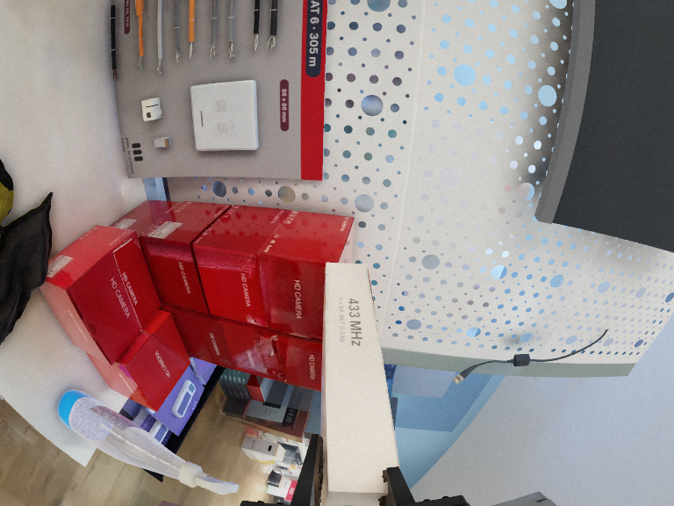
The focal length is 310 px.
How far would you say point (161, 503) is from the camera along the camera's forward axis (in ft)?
0.247

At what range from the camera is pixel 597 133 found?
0.225 meters

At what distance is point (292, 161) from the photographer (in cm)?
35.9

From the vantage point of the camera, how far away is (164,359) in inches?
14.87

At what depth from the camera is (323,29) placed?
0.271 m

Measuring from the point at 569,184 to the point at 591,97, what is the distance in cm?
9.8

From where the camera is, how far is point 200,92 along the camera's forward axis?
1.017 ft

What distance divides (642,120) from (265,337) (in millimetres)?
526

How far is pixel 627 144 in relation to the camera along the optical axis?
21.7 centimetres

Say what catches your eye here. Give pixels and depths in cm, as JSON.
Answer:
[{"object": "black cable adapter", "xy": [521, 362], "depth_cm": 39.8}, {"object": "long white box", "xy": [355, 357], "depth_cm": 18.6}]

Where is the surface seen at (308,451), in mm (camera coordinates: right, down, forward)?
(-16, 109, 145)

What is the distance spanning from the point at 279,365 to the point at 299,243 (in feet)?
0.610

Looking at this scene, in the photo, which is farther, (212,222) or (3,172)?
(212,222)

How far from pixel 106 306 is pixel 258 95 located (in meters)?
0.301

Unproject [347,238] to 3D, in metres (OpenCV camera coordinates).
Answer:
(0.011, -0.016, 0.341)

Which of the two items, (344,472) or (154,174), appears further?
(154,174)

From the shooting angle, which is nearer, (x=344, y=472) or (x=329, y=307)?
(x=344, y=472)

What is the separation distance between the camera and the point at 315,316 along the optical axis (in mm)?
343
